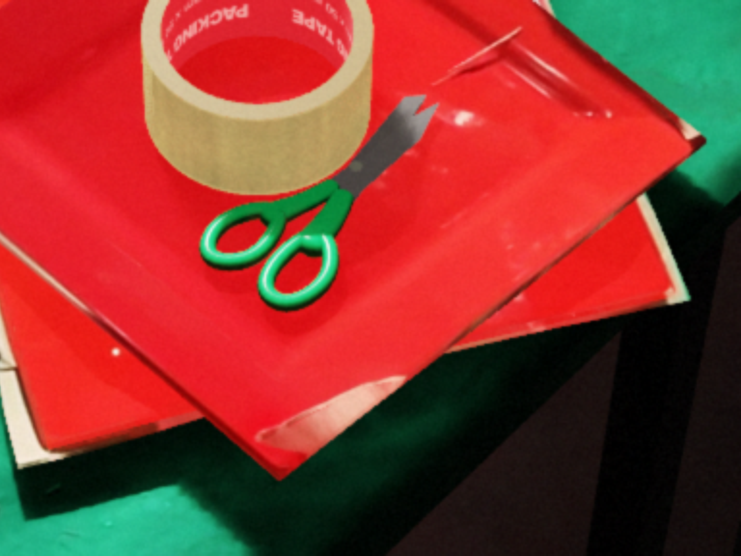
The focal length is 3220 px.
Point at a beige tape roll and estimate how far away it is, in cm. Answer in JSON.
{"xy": [215, 143], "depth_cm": 125.2}
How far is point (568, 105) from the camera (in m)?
1.292
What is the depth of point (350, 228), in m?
1.264
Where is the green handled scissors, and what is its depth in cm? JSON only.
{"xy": [365, 161], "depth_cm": 127.7}
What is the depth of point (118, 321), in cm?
122.0
